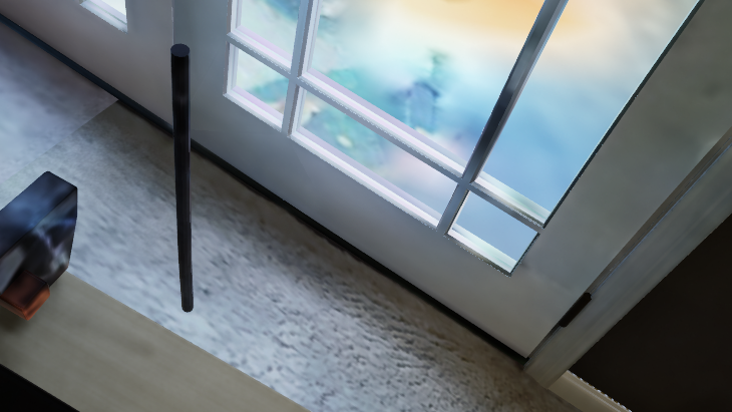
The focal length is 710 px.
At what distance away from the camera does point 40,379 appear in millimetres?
536

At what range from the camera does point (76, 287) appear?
58.6 centimetres

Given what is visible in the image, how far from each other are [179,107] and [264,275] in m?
1.145

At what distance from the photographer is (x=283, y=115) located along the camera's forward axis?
1348 mm

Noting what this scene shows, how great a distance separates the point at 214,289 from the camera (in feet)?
4.583

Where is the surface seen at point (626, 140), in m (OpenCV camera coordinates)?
(0.355, -0.089, 0.971)

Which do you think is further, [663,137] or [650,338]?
[650,338]

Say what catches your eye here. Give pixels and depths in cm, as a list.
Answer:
- thin black cylinder (178, 110): 31.6 cm

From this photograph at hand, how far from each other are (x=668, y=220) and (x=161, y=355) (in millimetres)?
743

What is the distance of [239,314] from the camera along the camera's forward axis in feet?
4.513

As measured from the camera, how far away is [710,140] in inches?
35.59

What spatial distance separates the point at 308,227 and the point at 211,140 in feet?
0.919

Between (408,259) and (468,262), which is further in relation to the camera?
(408,259)

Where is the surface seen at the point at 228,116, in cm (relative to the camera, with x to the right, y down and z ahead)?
(-28.0, -18.1, 144.1)

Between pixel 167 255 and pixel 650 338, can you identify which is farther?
pixel 167 255

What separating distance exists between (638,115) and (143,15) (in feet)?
3.081

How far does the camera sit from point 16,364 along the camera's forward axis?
53.9cm

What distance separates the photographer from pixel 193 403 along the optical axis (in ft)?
1.798
